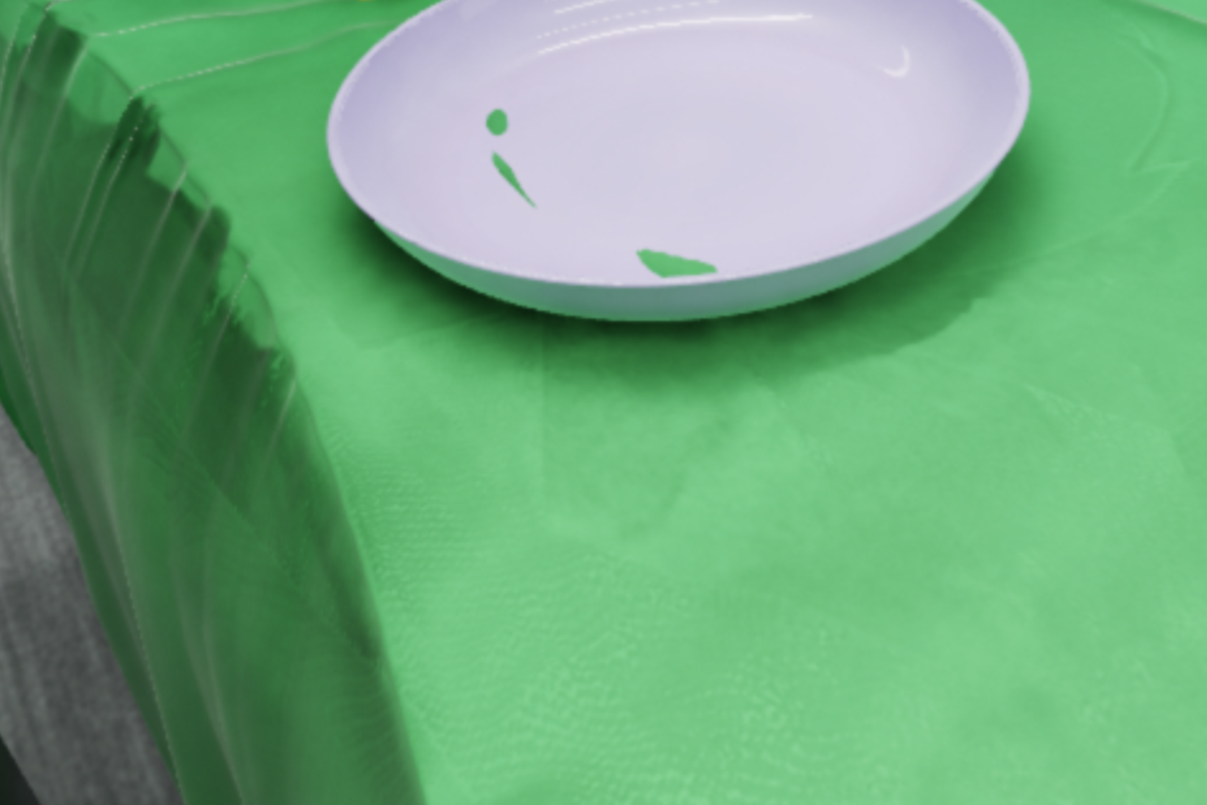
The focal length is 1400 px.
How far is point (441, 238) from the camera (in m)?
0.38
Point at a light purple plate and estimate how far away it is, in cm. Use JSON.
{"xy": [826, 57], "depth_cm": 45.5}
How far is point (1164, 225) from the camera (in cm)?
37.2
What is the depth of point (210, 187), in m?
0.42
